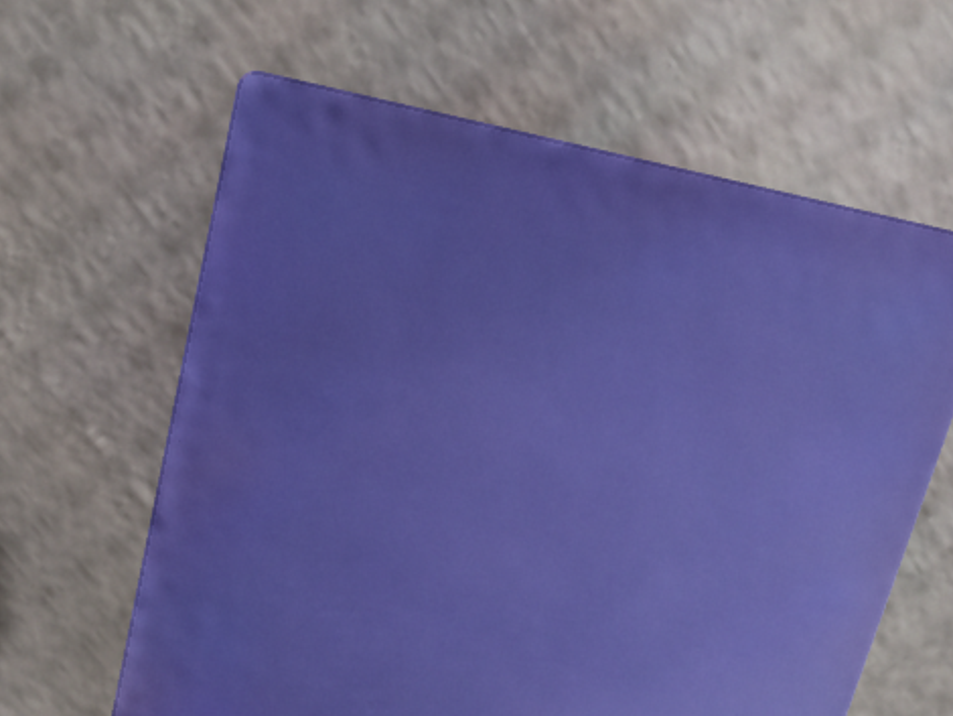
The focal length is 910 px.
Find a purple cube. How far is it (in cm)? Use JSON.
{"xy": [619, 686], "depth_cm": 8.5}
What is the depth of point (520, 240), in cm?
7.6
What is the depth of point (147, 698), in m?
0.085
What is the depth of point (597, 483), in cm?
8.1
